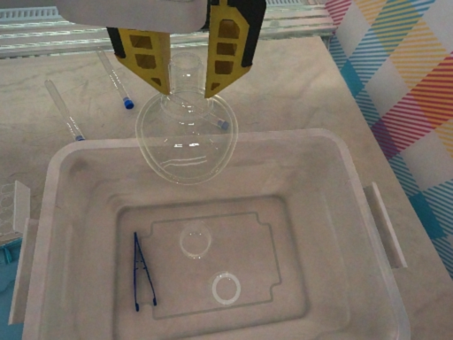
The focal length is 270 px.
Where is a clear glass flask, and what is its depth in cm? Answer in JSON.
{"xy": [173, 150], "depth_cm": 18.0}
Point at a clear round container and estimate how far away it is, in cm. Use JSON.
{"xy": [198, 237], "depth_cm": 42.1}
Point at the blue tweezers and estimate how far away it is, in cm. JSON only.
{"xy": [135, 248], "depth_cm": 39.6}
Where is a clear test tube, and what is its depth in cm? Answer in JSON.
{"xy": [118, 82], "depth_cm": 51.3}
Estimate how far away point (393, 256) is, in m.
0.289
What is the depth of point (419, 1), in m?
0.467
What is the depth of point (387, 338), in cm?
24.7
